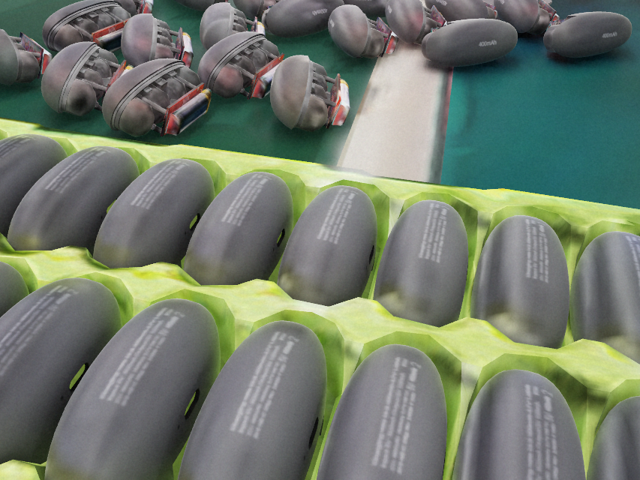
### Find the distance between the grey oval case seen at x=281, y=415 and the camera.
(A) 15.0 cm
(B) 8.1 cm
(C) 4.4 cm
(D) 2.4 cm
(A) 15.0 cm

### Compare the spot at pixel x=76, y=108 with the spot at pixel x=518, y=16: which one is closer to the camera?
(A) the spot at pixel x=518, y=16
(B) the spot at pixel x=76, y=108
(B) the spot at pixel x=76, y=108

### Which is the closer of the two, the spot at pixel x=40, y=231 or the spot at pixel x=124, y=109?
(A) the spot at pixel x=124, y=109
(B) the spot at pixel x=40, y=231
(B) the spot at pixel x=40, y=231

